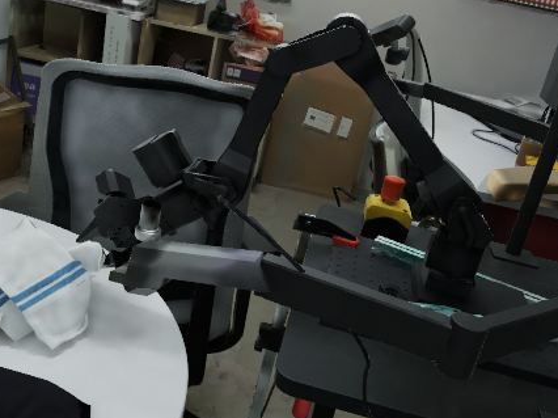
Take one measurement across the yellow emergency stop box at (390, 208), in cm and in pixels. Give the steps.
True size: about 7.8 cm
Edge pixels: (364, 204), (409, 211)
Size in the image = sqrt((409 - 364)^2 + (211 - 204)^2) = 46 px
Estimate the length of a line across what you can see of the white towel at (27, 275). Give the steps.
True size: about 16.2 cm
Edge pixels: (11, 339), (40, 228)
Size in the image = sqrt((40 - 11)^2 + (339 - 228)^2) = 115 px
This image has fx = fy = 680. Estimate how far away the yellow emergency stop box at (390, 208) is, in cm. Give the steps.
Depth = focal length * true size / size in the image = 680 * 7.8 / 46 = 115.3 cm
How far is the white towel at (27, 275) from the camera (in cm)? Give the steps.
Depth = focal length * true size / size in the image = 680 * 16.2 / 115 = 95.8 cm
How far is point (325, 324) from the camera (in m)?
0.85
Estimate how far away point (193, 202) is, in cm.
93.0
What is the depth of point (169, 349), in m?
0.93
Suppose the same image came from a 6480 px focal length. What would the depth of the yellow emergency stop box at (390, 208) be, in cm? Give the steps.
Depth = focal length * true size / size in the image = 6480 * 7.8 / 46 = 1098.8 cm
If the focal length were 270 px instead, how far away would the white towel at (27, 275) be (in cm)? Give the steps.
Depth = focal length * true size / size in the image = 270 * 16.2 / 115 = 38.0 cm
